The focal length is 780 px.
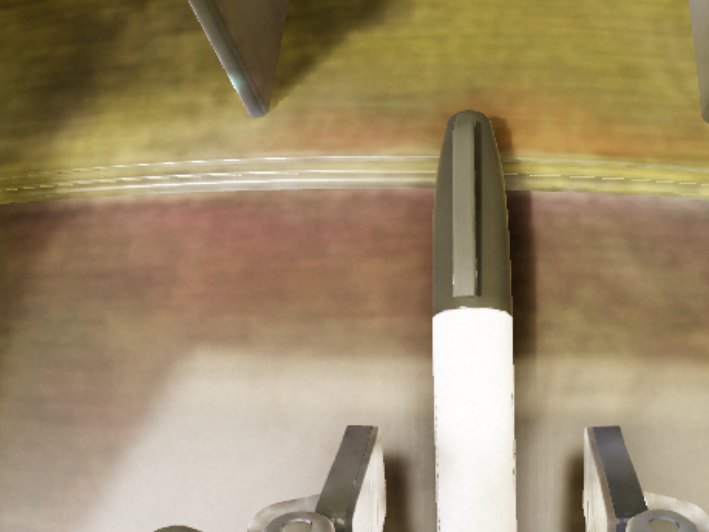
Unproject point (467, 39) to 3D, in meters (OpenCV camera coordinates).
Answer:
(0.030, -0.064, 0.211)

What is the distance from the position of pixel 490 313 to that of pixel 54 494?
0.12 metres

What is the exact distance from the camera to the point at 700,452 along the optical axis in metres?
0.17

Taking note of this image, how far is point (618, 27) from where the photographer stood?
0.20 m

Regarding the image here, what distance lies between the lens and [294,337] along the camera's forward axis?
0.636 feet

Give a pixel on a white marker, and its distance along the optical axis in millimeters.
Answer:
(482, 390), 162 millimeters

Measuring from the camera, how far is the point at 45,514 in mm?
190

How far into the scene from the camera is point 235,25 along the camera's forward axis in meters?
0.18

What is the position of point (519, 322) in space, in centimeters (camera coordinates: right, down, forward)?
(4.0, 1.3, 18.5)

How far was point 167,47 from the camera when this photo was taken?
0.23 metres

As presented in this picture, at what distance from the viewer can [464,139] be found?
0.18 metres

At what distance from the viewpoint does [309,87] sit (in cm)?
21.4

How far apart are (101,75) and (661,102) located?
164 mm
